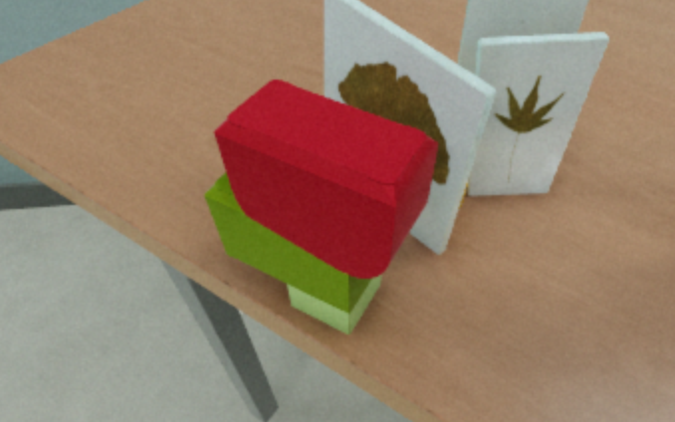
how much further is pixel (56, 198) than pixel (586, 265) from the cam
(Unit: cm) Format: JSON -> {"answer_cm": 104.8}
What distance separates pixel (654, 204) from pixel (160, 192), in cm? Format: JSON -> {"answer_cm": 28.8}
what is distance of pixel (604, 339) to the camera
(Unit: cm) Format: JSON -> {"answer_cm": 19.3}
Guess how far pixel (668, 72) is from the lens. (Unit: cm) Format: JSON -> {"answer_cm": 33.7}
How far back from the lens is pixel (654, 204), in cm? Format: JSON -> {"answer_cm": 24.6}
